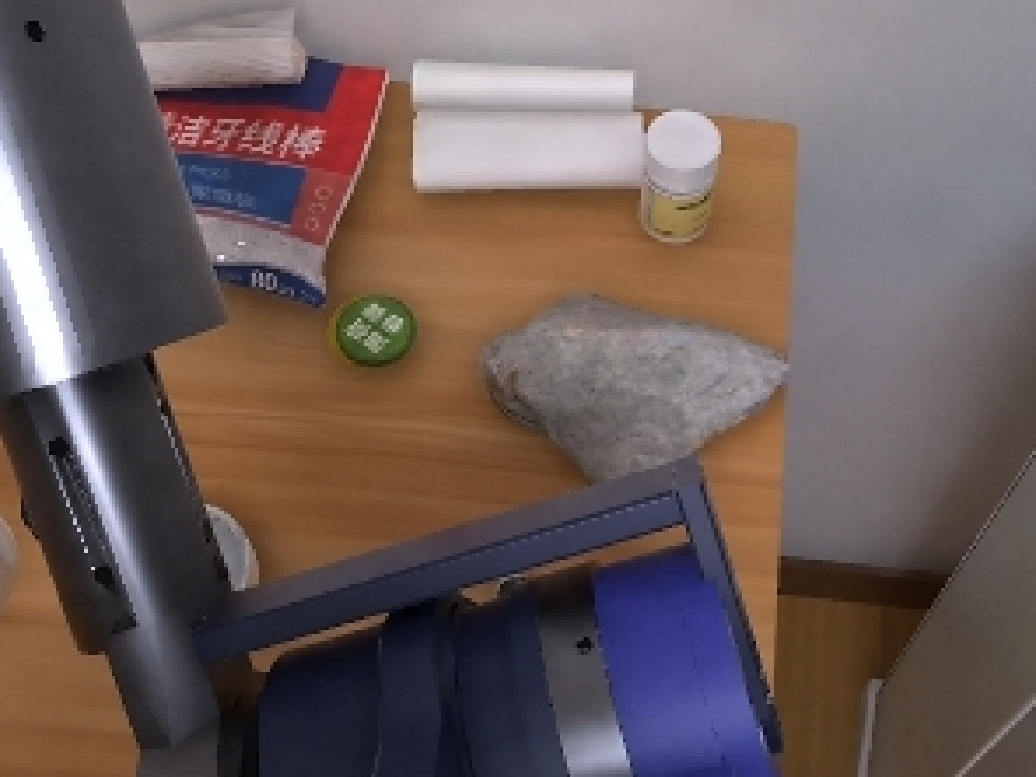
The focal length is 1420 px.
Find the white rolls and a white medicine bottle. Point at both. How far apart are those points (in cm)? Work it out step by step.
White rolls: at (495, 162), depth ≈ 75.2 cm
White medicine bottle: at (684, 215), depth ≈ 74.2 cm
Offset across the image ≈ 10.3 cm
Depth offset = 75.2 - 74.2 = 1.0 cm
Distance = √(offset across the image² + depth offset²) = √(10.3² + 1.0²) = 10.3 cm
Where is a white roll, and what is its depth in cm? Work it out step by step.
Pixel: (579, 92)
Opposite edges: (410, 85), (633, 85)
Apparent size = 633 - 410 = 223 px
Real size ≈ 12.0 cm
Depth = focal length · real size / apparent size = 1420 · 12.0 / 223 = 76.4 cm
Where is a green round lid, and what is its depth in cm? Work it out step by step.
Pixel: (369, 323)
Opposite edges: (336, 330), (416, 330)
Apparent size = 416 - 336 = 80 px
Real size ≈ 4.0 cm
Depth = focal length · real size / apparent size = 1420 · 4.0 / 80 = 71.0 cm
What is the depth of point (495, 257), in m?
0.757
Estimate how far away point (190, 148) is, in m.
0.751
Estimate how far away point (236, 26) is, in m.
0.780
